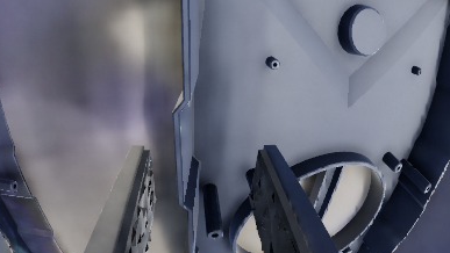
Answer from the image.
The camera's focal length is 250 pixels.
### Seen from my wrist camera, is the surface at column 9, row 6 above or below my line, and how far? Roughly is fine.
6 centimeters up.

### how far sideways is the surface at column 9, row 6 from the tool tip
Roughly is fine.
9 centimeters to the left.

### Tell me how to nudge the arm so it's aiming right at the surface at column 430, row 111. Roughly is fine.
15 centimeters to the right, 1 centimeter up.

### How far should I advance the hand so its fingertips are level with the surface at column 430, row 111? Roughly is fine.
Roughly 3 centimeters.

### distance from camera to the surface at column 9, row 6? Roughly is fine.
Roughly 9 centimeters.

